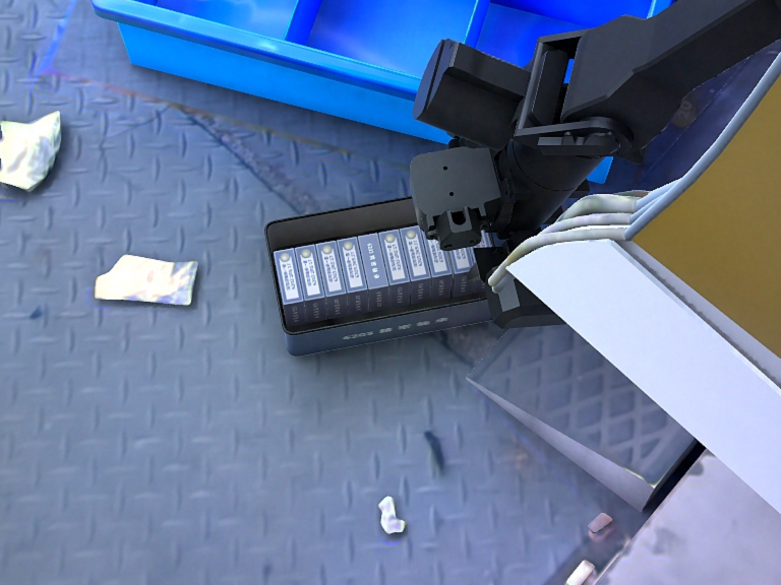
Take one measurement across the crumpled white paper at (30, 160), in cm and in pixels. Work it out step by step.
Actual size ≈ 5.9 cm
Edges: (30, 122), (30, 191)
Size in the image = 191 − 122 = 69 px
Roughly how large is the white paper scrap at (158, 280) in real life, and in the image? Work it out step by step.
Actual size ≈ 7.4 cm
Edges: (100, 276), (194, 283)
Size in the image = √((194 − 100)² + (283 − 276)²) = 94 px
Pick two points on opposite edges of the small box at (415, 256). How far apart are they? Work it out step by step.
Actual size ≈ 6.2 cm
Edges: (411, 226), (422, 301)
Size in the image = √((422 − 411)² + (301 − 226)²) = 76 px
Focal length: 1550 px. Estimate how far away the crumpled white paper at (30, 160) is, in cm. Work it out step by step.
Distance from the camera = focal length × actual size / size in the image = 1550 × 5.9 / 69 = 132.5 cm
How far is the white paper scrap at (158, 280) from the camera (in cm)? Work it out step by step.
Distance from the camera = focal length × actual size / size in the image = 1550 × 7.4 / 94 = 122.0 cm
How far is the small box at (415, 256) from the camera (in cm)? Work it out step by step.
Distance from the camera = focal length × actual size / size in the image = 1550 × 6.2 / 76 = 126.4 cm
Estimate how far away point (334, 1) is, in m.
1.317
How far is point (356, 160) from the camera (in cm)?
126.2
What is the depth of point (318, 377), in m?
1.189
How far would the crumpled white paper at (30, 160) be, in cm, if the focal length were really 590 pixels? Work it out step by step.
Distance from the camera = focal length × actual size / size in the image = 590 × 5.9 / 69 = 50.4 cm
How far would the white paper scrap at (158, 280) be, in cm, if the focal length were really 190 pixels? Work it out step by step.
Distance from the camera = focal length × actual size / size in the image = 190 × 7.4 / 94 = 15.0 cm
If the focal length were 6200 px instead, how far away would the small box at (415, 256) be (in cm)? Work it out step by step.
Distance from the camera = focal length × actual size / size in the image = 6200 × 6.2 / 76 = 505.8 cm
